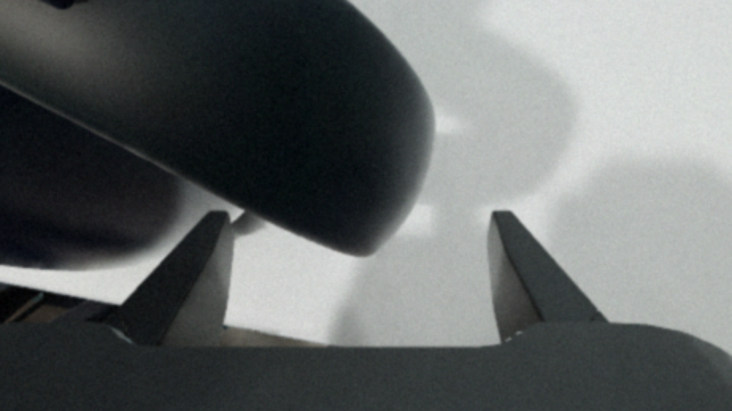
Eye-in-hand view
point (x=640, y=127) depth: 284 mm
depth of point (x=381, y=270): 280 mm
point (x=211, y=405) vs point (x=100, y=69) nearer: point (x=211, y=405)
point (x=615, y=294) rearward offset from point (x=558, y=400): 253 mm
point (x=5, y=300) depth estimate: 755 mm
